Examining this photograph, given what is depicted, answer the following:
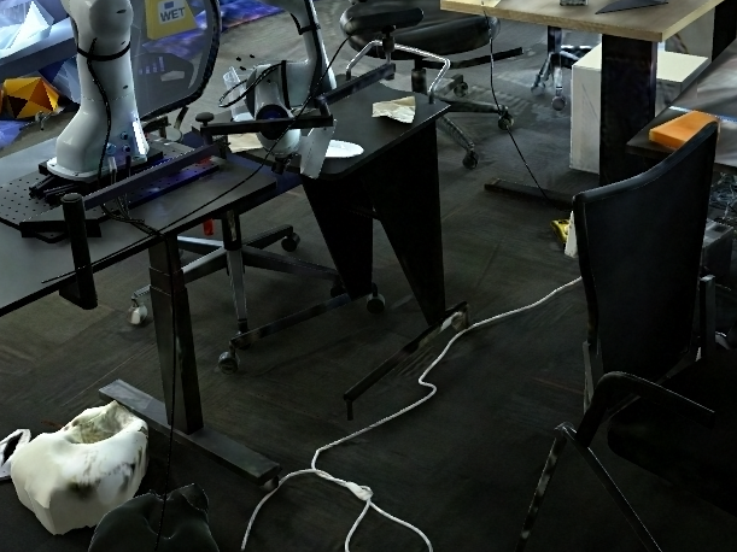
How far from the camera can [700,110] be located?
12.663 feet

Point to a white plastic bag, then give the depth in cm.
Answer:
(103, 476), 328.7 cm

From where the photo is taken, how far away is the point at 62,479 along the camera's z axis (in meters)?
3.286

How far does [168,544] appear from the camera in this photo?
3.106 metres

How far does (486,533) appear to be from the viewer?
3.244 m

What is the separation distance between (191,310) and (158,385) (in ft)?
1.318

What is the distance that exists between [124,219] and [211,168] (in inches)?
11.36

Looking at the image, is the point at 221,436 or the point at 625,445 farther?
the point at 221,436

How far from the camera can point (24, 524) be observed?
3357mm

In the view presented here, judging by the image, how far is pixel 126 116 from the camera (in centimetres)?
303.7

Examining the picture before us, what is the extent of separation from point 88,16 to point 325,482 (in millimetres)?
1248

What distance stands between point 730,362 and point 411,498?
0.843 metres

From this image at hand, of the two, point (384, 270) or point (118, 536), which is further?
point (384, 270)

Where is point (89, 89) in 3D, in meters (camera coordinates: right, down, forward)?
(-0.579, -0.387, 3.003)

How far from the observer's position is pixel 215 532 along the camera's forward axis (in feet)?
10.818

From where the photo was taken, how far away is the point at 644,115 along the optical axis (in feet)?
14.437

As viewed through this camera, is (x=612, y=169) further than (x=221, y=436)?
Yes

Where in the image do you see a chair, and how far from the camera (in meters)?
(629,219), 2.734 meters

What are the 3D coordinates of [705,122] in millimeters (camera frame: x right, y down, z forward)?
(860, -393, 3692)
